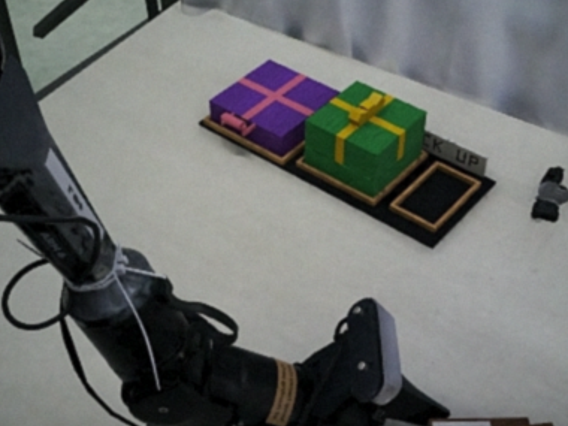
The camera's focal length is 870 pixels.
Estimate the camera's range to the cube near (362, 109).
Answer:
Looks like 880 millimetres.
Compute the depth of the tray near (413, 192) in camera coordinates.
Answer:
Estimated at 901 millimetres.
Kindly provide the distance between the cube near (362, 109) and the spot at pixel (501, 405).
Answer:
Close to 324 millimetres.
Is the spot at pixel (281, 414) more in the foreground than the spot at pixel (323, 121)? Write 1 for yes and 0 for no.
Answer:
1
Give me the range from the camera to the spot at pixel (420, 313).
Answer:
Somewhere near 791 millimetres.
The spot at pixel (544, 160) is how far from the camera?
Answer:
The depth is 944 millimetres.
